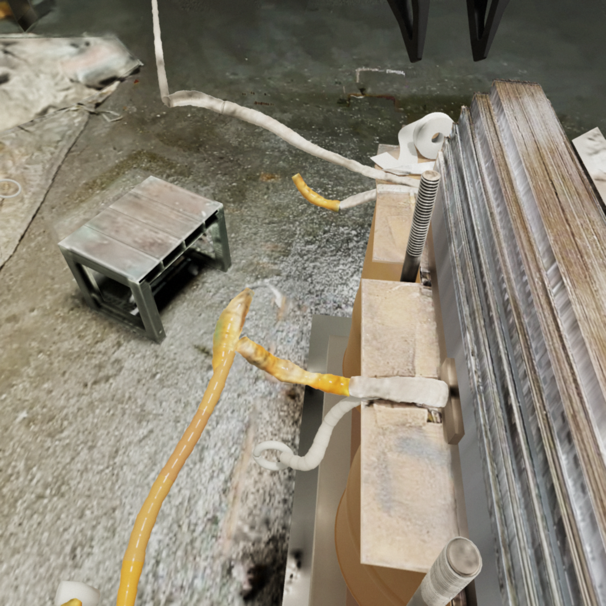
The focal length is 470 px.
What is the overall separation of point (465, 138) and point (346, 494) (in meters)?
0.310

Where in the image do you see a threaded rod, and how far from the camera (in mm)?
(420, 228), 306 mm

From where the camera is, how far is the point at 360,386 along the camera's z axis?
0.266 meters

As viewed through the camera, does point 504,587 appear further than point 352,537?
No

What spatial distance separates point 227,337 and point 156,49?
0.322 m

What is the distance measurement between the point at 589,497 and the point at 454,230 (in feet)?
0.619

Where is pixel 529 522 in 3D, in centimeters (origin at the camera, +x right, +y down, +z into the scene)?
(9.1, 8.8, 18.8)

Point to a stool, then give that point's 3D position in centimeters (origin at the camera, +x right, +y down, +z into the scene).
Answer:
(144,249), at (-27.1, -9.2, 80.0)

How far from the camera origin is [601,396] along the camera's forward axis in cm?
18.9

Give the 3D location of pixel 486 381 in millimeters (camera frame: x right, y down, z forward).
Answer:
(92, 40, 235)

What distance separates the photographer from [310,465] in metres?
0.283

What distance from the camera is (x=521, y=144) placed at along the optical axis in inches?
11.95

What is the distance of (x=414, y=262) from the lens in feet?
1.077

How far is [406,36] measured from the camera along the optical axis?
0.367m

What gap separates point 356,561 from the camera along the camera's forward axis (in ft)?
1.333

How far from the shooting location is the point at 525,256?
25.0cm

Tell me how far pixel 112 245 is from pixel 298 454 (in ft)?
1.532

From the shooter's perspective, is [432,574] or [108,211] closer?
[432,574]

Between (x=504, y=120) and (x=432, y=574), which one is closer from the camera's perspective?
(x=432, y=574)
